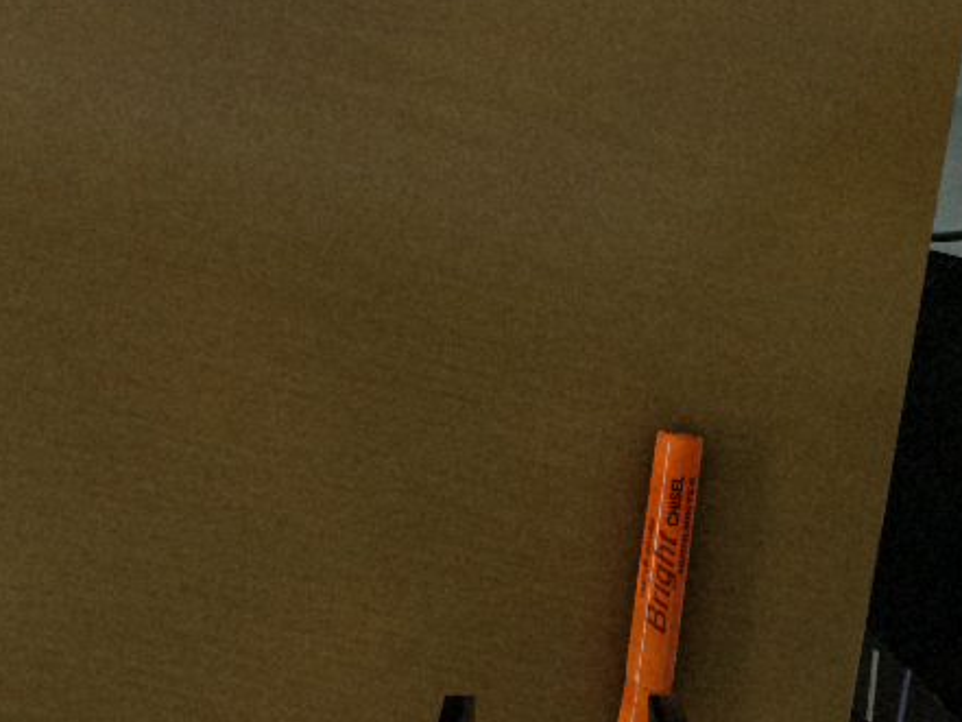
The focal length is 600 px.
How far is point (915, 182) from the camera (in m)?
0.264
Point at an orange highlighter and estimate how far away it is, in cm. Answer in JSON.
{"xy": [688, 450], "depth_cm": 23.0}
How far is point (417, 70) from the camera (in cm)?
26.0
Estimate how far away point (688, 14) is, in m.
0.268
